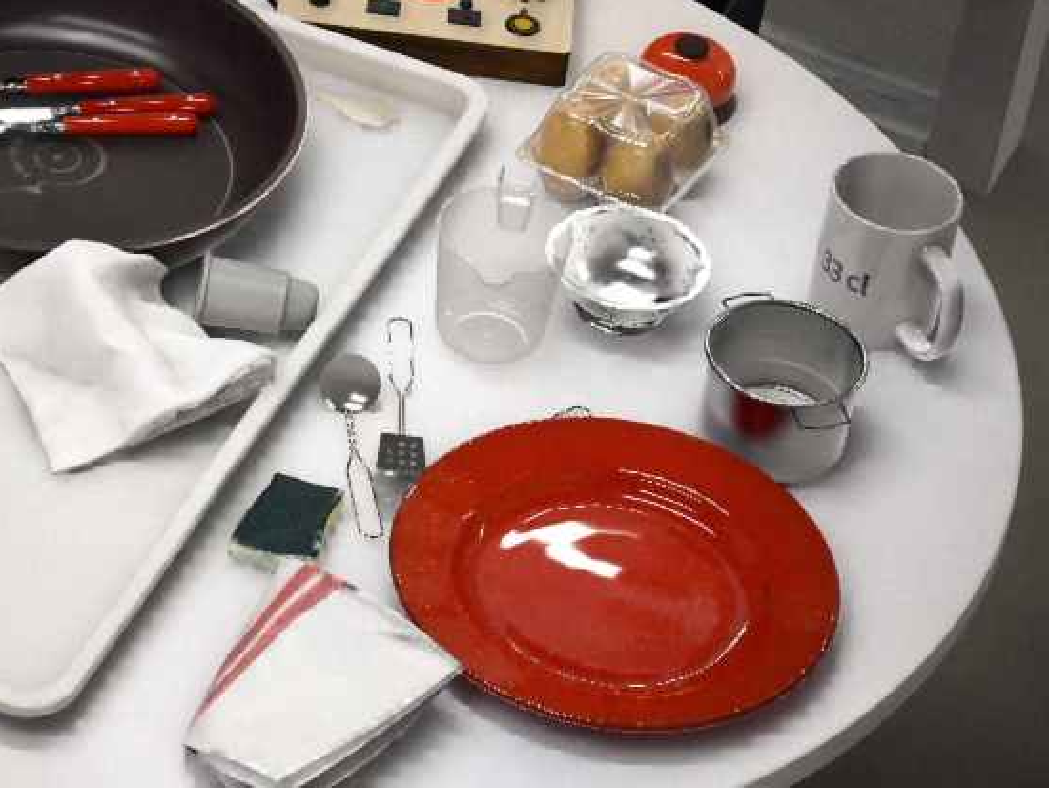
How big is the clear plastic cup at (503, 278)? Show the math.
Actual size: about 11.0 cm
Edge pixels: (502, 364), (506, 183)
Apparent size = sqrt((506 - 502)^2 + (364 - 183)^2) = 181 px
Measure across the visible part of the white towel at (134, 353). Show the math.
Actual size: about 12.7 cm
Edge pixels: (79, 240), (171, 429)
Apparent size = sqrt((171 - 79)^2 + (429 - 240)^2) = 210 px
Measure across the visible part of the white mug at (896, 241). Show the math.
Actual size: about 12.3 cm
Edge pixels: (875, 350), (914, 154)
Apparent size = sqrt((914 - 875)^2 + (350 - 154)^2) = 200 px
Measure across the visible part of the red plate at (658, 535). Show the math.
Actual size: about 25.9 cm
Edge pixels: (391, 529), (839, 619)
Apparent size = sqrt((839 - 391)^2 + (619 - 529)^2) = 457 px
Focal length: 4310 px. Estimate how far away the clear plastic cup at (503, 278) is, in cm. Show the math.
Depth = focal length * actual size / apparent size = 4310 * 11.0 / 181 = 261.9 cm
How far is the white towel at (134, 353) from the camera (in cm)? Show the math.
Depth = focal length * actual size / apparent size = 4310 * 12.7 / 210 = 260.7 cm
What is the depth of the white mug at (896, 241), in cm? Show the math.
Depth = focal length * actual size / apparent size = 4310 * 12.3 / 200 = 265.1 cm
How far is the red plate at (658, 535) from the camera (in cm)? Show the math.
Depth = focal length * actual size / apparent size = 4310 * 25.9 / 457 = 244.3 cm
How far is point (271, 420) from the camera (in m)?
2.553
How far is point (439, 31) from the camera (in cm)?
281.7
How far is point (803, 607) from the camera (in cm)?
244.6
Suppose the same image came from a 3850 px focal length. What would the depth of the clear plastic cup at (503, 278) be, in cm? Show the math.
Depth = focal length * actual size / apparent size = 3850 * 11.0 / 181 = 234.0 cm
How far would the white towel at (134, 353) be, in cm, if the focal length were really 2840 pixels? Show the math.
Depth = focal length * actual size / apparent size = 2840 * 12.7 / 210 = 171.8 cm
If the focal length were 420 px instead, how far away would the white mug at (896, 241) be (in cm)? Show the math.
Depth = focal length * actual size / apparent size = 420 * 12.3 / 200 = 25.8 cm
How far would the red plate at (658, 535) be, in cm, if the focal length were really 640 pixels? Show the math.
Depth = focal length * actual size / apparent size = 640 * 25.9 / 457 = 36.3 cm
